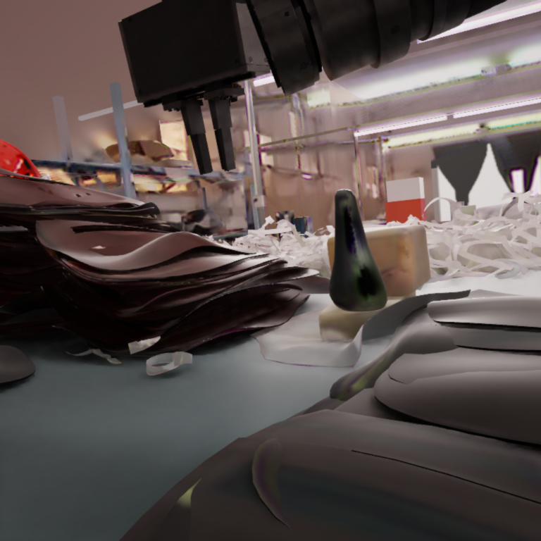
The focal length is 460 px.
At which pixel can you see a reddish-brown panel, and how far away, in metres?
(56,231), 0.631 metres

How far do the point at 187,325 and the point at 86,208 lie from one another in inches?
14.57

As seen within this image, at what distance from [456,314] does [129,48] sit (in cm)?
42.8

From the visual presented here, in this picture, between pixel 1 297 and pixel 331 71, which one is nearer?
pixel 331 71

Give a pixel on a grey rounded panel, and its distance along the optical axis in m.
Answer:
(405, 363), 0.318 m

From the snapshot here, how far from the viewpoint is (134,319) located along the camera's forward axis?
1.746 feet

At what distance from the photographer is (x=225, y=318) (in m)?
0.601

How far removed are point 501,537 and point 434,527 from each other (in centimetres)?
1.9

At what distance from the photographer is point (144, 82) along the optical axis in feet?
1.605

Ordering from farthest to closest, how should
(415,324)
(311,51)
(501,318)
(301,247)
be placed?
(301,247) → (415,324) → (501,318) → (311,51)

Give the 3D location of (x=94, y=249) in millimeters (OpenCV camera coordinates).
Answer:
(-241, -28, 626)

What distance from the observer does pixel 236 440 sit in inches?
8.42

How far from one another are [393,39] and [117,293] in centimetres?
40.5

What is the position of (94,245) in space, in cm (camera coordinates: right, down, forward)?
(-24.4, -3.5, 63.6)

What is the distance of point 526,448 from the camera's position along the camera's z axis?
0.191 m

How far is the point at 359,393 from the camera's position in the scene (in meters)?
0.292

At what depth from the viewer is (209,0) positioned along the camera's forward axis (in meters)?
0.419

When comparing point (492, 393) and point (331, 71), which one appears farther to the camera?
point (331, 71)

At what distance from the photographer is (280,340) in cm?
51.7
